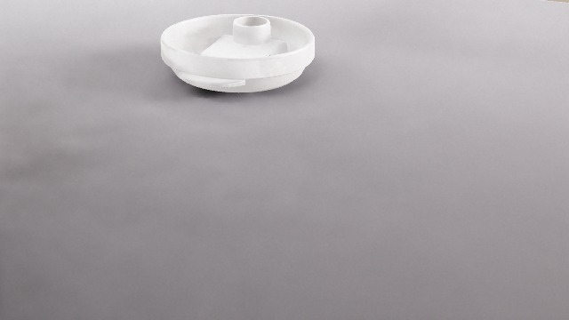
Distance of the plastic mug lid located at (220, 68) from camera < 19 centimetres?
no

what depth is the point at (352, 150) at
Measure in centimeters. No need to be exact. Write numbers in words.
thirty-one centimetres

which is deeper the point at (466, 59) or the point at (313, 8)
the point at (313, 8)

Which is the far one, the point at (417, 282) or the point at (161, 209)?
the point at (161, 209)

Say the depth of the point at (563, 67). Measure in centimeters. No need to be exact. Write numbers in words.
forty-two centimetres

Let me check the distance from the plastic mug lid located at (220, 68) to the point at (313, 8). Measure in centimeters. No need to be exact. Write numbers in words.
twenty centimetres

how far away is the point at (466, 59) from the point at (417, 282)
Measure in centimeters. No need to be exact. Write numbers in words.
twenty-four centimetres

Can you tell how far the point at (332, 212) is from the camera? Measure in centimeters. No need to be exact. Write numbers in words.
twenty-six centimetres

